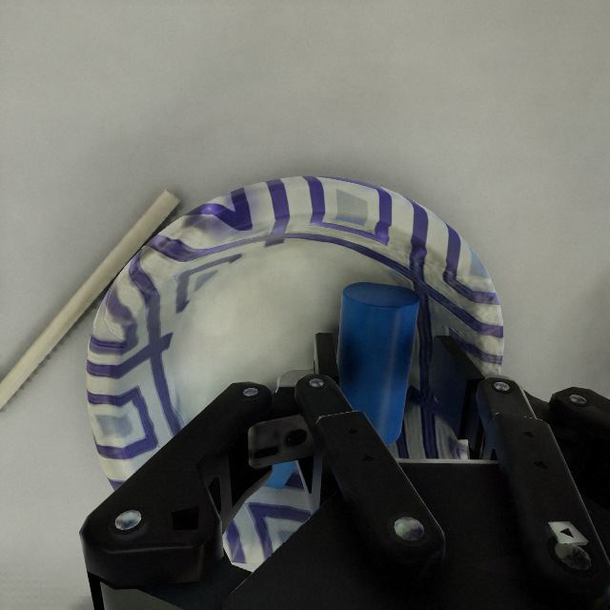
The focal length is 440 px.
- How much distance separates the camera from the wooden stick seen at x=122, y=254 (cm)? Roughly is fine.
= 15
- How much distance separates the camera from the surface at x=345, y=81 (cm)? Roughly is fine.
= 15
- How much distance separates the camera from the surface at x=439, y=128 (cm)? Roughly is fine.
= 16
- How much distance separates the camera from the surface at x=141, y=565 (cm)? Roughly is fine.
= 7
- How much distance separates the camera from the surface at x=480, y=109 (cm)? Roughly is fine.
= 17
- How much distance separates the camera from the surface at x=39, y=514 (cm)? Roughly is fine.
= 19
